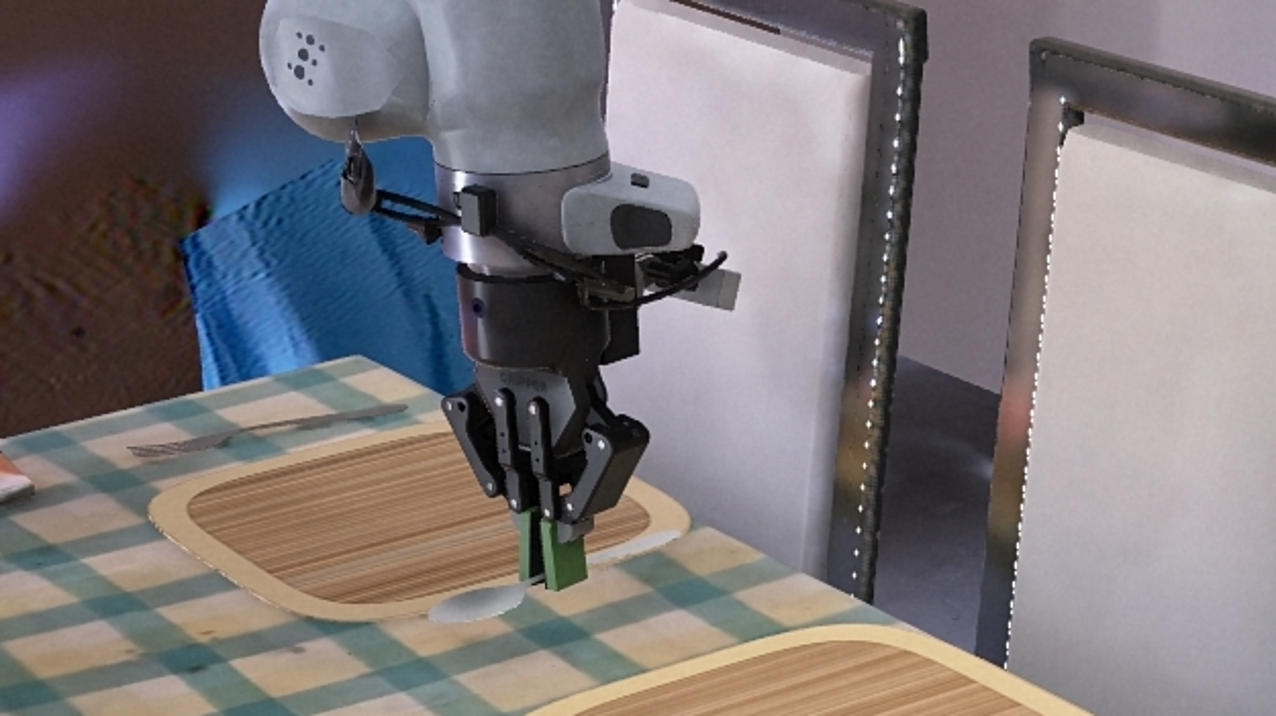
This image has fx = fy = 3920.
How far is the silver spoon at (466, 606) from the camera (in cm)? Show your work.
Physical span ~ 5.2 cm
Endpoints: (429, 616), (524, 592)
Span in pixels = sqrt((524 - 429)**2 + (616 - 592)**2) = 98 px
Distance = focal length * physical span / span in pixels = 3920 * 5.2 / 98 = 208.0 cm
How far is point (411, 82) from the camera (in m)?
1.938
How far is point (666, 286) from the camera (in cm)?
207.1
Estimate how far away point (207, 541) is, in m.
2.197
